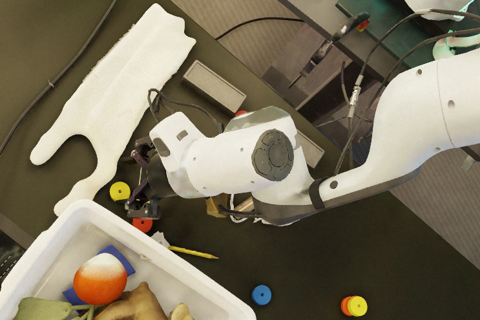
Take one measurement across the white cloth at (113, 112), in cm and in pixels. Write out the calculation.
Physical size: about 12.7 cm
Endpoints: (78, 87), (135, 128)
Apparent size = sqrt((135 - 78)^2 + (128 - 87)^2) = 70 px
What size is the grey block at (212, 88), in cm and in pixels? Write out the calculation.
Physical size: about 12.5 cm
Endpoints: (187, 70), (239, 107)
Apparent size = sqrt((239 - 187)^2 + (107 - 70)^2) = 64 px
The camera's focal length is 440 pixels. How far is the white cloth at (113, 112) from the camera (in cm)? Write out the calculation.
Depth = focal length * physical size / apparent size = 440 * 12.7 / 70 = 79.8 cm
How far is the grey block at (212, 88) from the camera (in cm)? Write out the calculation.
Depth = focal length * physical size / apparent size = 440 * 12.5 / 64 = 85.9 cm
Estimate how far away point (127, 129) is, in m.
0.824
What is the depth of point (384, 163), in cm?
56.7
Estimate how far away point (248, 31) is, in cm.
182.4
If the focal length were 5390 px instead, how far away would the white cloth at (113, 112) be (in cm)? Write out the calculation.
Depth = focal length * physical size / apparent size = 5390 * 12.7 / 70 = 977.9 cm
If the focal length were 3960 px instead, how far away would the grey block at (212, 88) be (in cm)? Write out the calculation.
Depth = focal length * physical size / apparent size = 3960 * 12.5 / 64 = 773.4 cm
